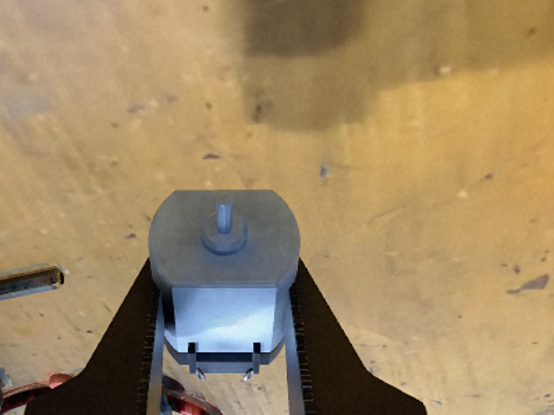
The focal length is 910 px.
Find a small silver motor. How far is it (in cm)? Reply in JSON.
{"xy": [254, 259], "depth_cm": 11.7}
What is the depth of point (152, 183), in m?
0.176
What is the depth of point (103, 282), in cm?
20.9
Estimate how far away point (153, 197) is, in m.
0.180
